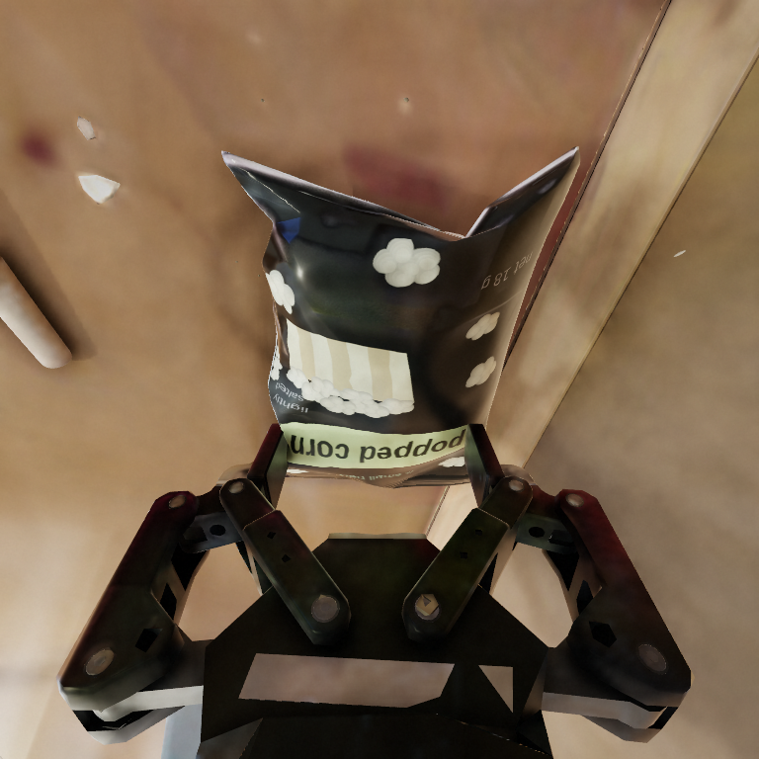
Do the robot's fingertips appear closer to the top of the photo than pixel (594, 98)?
No.
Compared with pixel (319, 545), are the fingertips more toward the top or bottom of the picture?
The fingertips are nearer the top of the picture than pixel (319, 545).
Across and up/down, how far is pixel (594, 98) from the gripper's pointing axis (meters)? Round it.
It's 0.09 meters right and 0.14 meters up in the gripper's frame.
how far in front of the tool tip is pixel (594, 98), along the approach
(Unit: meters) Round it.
Around 0.03 meters to go.
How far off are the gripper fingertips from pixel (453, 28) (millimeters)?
Distance is 157 millimeters.
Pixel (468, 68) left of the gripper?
no
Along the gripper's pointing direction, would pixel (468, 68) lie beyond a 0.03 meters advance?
no
